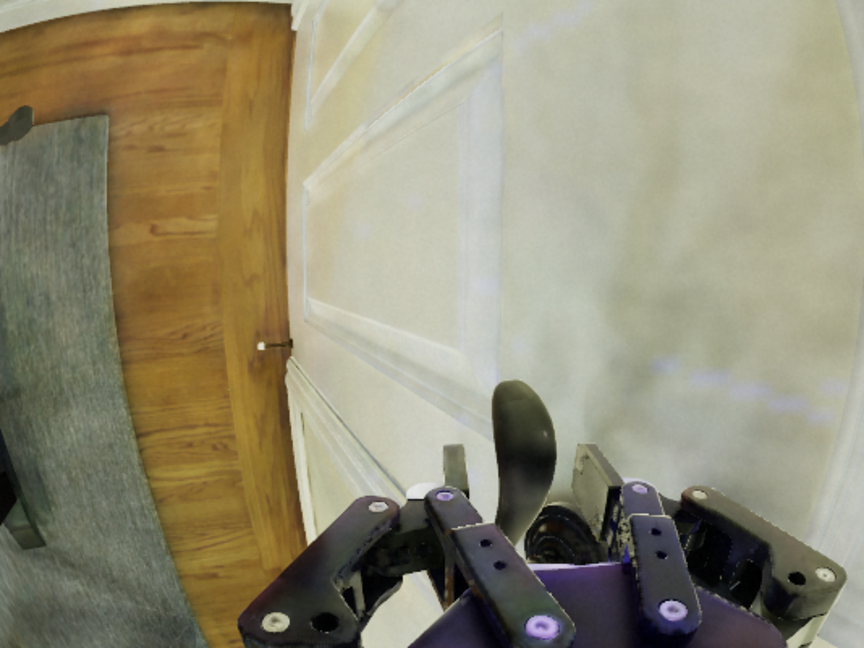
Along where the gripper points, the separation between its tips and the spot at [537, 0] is 5.1 centimeters.
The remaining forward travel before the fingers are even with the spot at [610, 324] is 1.4 centimeters.
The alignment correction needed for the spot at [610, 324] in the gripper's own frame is 3.8 centimeters to the right and 5.5 centimeters up.
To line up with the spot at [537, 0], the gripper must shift right.
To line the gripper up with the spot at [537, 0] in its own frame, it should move 1.9 centimeters to the right and 22.1 centimeters up.
